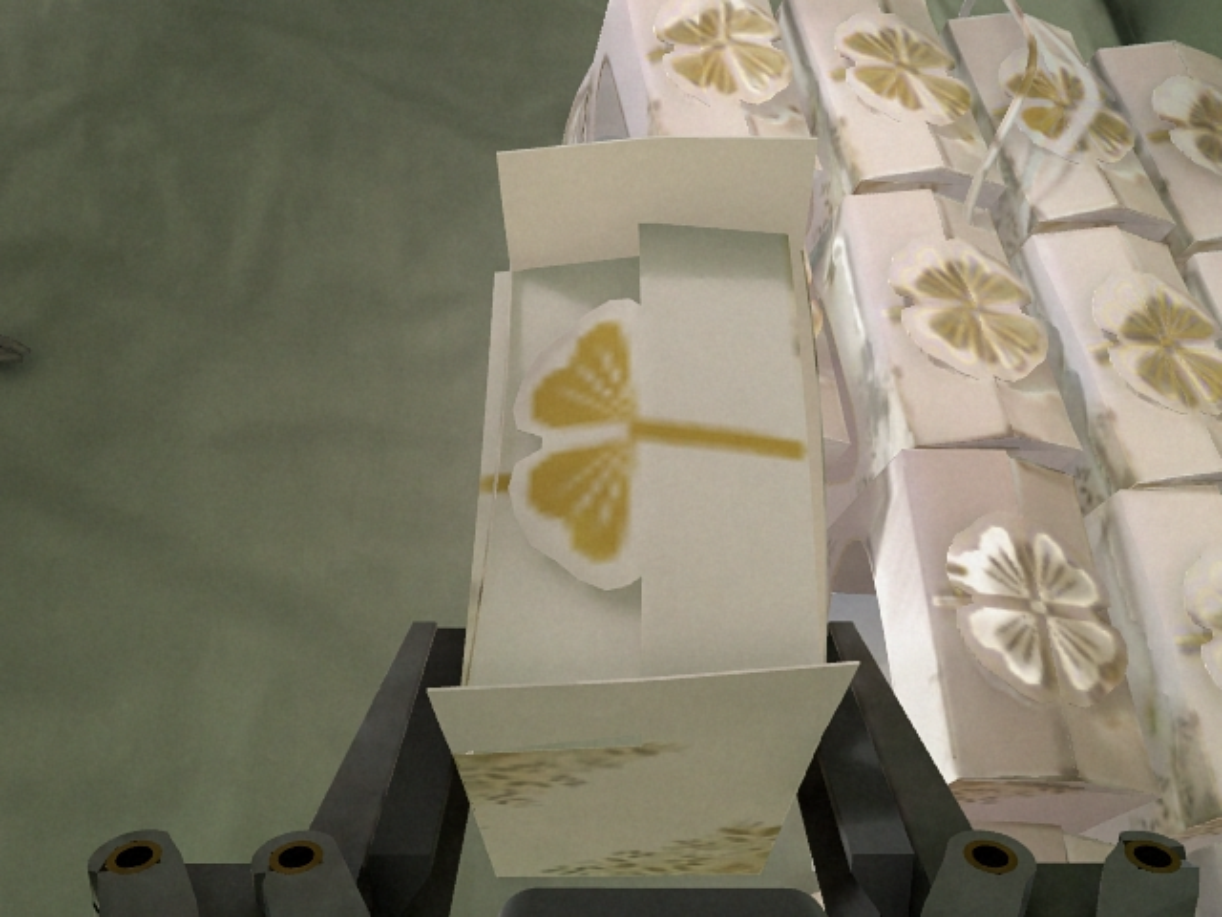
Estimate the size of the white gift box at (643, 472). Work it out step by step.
True span ≈ 13.0 cm
Endpoints: (643, 137), (643, 874)
Apparent span = 874 - 137 = 737 px
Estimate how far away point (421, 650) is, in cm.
19.4
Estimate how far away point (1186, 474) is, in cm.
32.9
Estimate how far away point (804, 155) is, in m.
0.189
